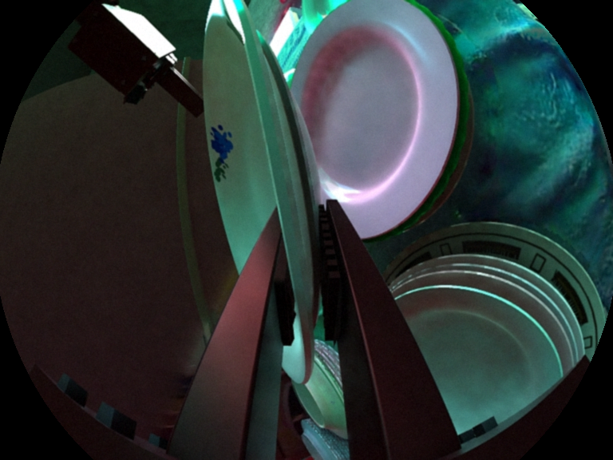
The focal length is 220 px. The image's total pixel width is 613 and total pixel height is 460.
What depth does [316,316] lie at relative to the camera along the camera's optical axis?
2.80 inches

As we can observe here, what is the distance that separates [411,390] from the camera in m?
0.02

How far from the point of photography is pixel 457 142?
8.8 centimetres

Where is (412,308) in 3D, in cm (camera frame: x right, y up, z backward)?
(7.9, -5.9, -14.1)

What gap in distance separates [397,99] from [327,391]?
0.43 meters

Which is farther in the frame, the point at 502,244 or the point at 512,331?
the point at 502,244

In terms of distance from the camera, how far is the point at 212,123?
18.2cm

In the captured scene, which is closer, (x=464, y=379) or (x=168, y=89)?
(x=464, y=379)

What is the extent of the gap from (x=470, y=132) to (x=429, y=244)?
9.2 centimetres

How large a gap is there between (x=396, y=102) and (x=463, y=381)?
0.792ft

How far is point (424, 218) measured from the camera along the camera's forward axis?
154mm

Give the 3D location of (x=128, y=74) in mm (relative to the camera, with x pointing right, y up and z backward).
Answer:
(-144, 125, -98)

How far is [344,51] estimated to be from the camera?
0.17m

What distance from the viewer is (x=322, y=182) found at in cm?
23.4

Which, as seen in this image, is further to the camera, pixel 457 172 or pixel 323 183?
pixel 323 183

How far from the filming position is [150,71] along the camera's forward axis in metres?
0.11

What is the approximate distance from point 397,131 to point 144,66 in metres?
0.21
